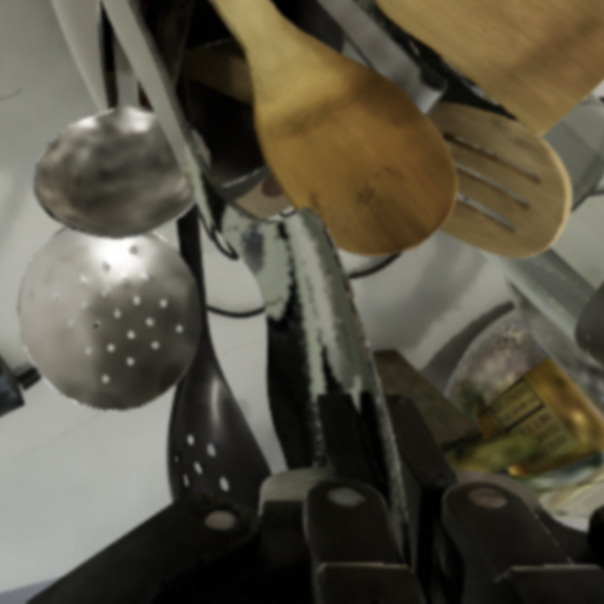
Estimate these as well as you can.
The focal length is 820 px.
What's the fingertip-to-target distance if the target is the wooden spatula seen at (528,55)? 6.6 in in a straight line.
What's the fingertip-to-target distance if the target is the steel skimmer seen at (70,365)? 8.1 in in a straight line.
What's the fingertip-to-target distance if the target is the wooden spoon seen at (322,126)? 6.7 in in a straight line.
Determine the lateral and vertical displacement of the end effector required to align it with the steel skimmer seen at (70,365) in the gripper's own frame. You'd move 3.5 in to the left and 2.1 in down.
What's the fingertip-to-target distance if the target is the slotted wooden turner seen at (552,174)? 7.5 in in a straight line.
